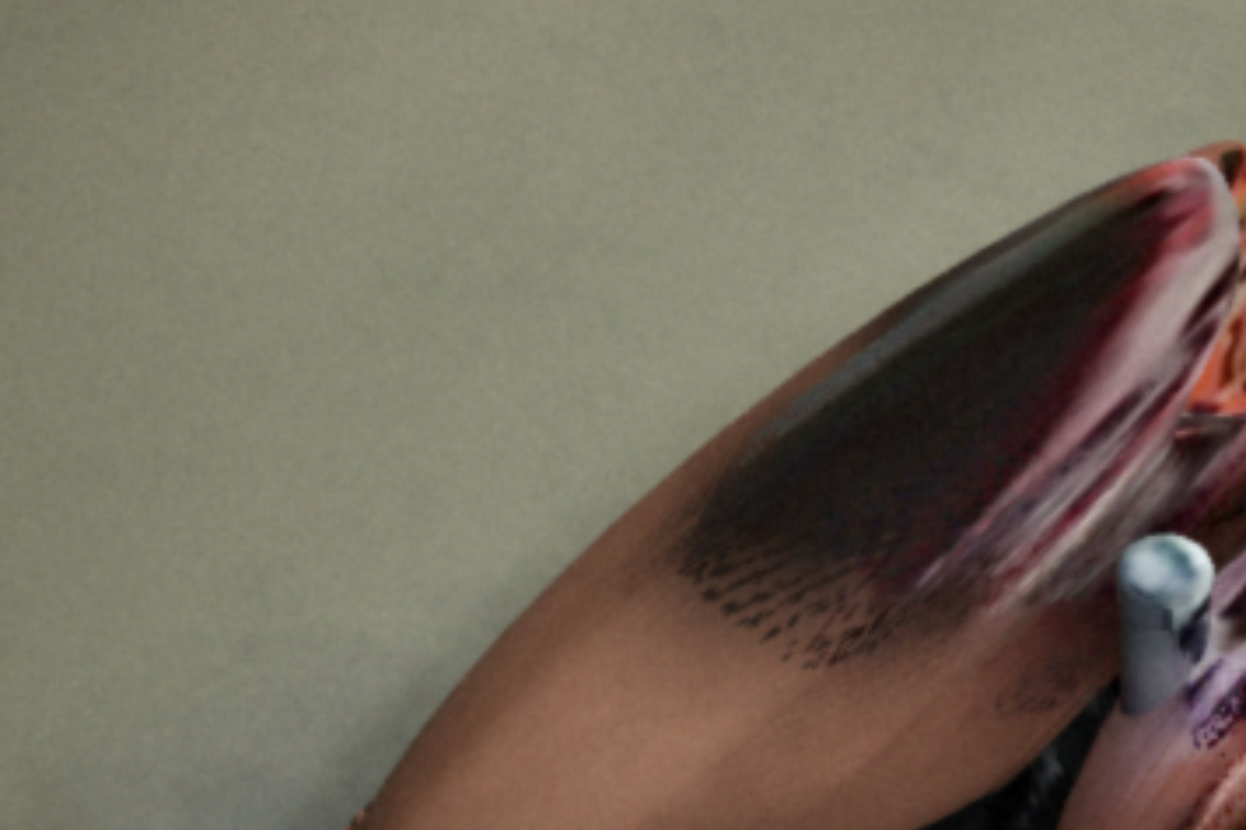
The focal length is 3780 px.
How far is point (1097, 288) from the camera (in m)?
2.27
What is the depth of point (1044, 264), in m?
2.29
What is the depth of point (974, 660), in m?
2.32
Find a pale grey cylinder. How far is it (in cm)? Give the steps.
Pixel: (1177, 576)
Edge pixels: (1165, 535), (1165, 703)
Size in pixels = 703 - 535 = 168 px
Actual size ≈ 10.7 cm
Depth = focal length · actual size / size in pixels = 3780 · 10.7 / 168 = 240.8 cm
